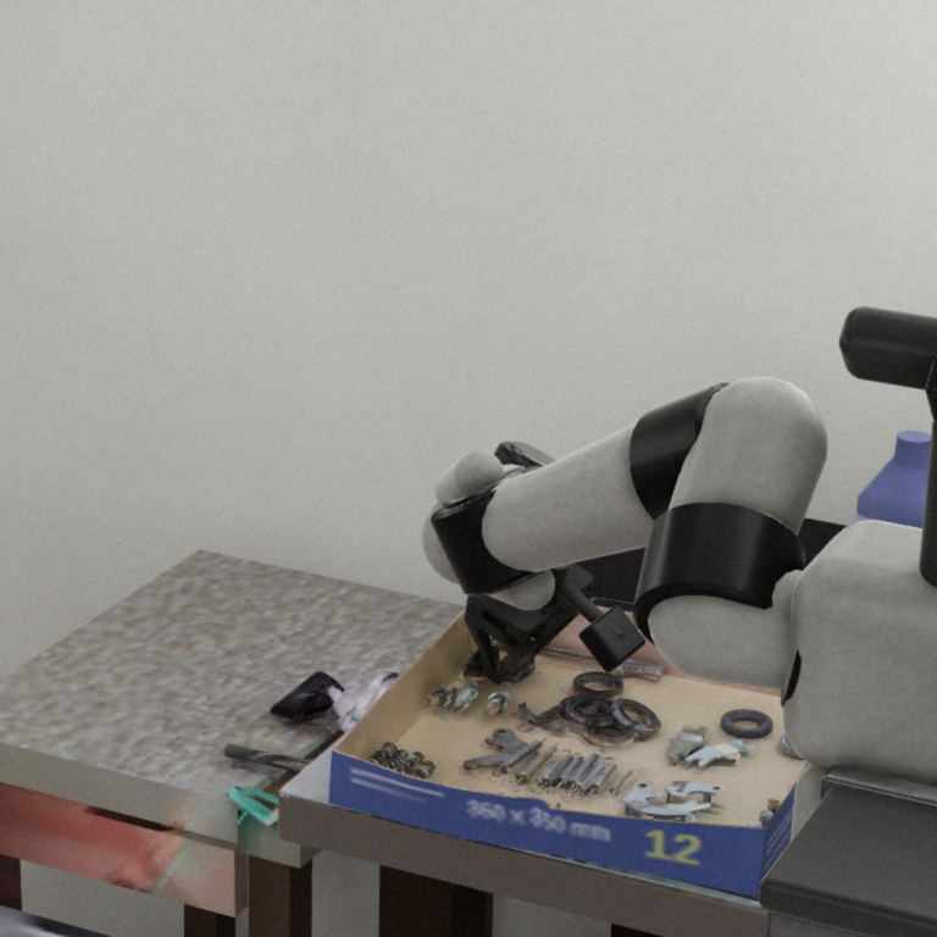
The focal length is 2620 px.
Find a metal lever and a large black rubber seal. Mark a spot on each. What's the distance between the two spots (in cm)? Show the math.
Metal lever: at (504, 741), depth ≈ 217.6 cm
Large black rubber seal: at (583, 677), depth ≈ 229.3 cm
Offset in the image plane ≈ 8.3 cm
Depth offset = 229.3 - 217.6 = 11.7 cm
Distance = √(offset in the image plane² + depth offset²) = √(8.3² + 11.7²) = 14.3 cm
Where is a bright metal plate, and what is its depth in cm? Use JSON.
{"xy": [726, 748], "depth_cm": 217.1}
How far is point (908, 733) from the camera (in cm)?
149.6
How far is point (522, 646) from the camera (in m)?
2.23
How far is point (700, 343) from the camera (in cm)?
271.8
